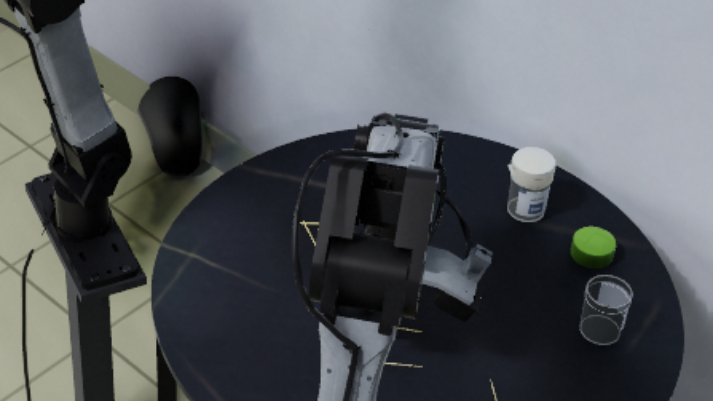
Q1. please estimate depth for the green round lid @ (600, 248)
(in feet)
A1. About 5.7 feet.

